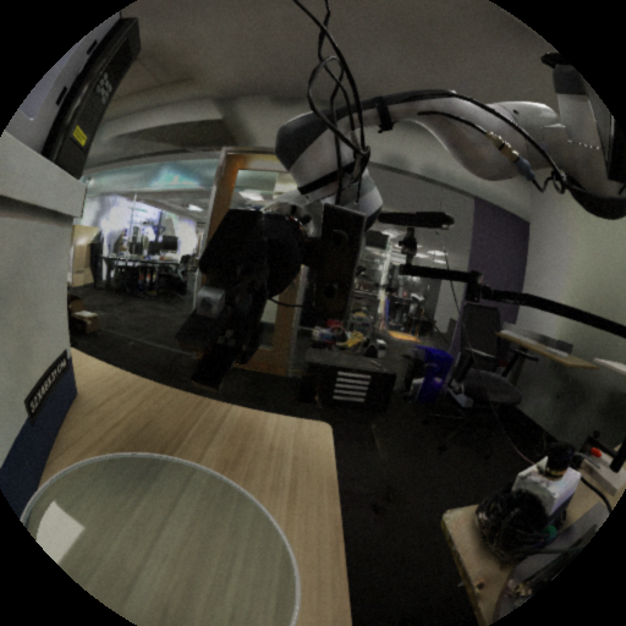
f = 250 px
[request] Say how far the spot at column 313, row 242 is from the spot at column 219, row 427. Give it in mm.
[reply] 278 millimetres
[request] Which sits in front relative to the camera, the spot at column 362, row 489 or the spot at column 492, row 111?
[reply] the spot at column 492, row 111
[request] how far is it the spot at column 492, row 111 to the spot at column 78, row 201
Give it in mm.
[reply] 479 millimetres
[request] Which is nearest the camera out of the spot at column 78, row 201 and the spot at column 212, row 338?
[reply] the spot at column 212, row 338
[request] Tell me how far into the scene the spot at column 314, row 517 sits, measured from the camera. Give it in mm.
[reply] 191 millimetres
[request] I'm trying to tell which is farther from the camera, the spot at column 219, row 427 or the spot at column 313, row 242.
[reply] the spot at column 219, row 427
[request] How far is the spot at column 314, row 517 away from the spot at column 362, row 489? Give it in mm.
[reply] 1139 millimetres
